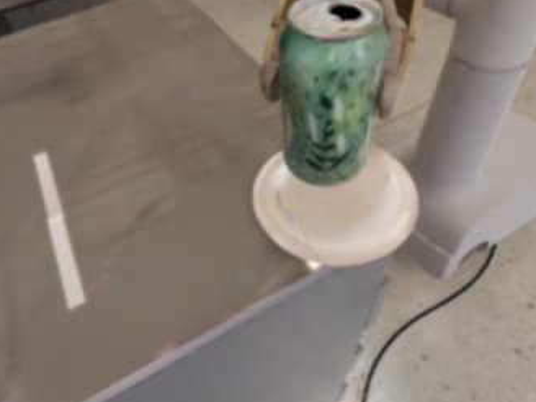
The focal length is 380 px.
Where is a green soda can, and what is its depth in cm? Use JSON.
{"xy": [329, 49], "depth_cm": 20.9}
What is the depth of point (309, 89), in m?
0.226
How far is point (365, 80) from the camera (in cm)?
22.2
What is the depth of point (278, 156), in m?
0.399
